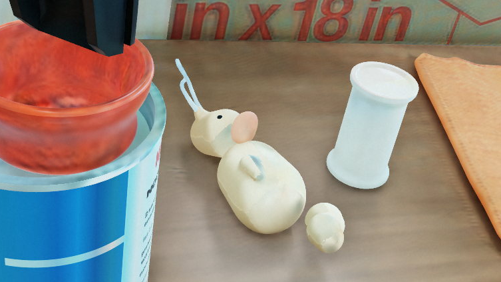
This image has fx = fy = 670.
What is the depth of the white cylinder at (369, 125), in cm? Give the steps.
Actual size ≈ 5.6 cm
Edges: (349, 185), (390, 64)
Size in pixels = √((390 − 349)² + (185 − 64)²) = 128 px
Depth = focal length × actual size ÷ size in pixels = 670 × 5.6 ÷ 128 = 29.3 cm
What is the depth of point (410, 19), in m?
0.422
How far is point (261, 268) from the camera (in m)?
0.252
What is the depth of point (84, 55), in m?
0.194
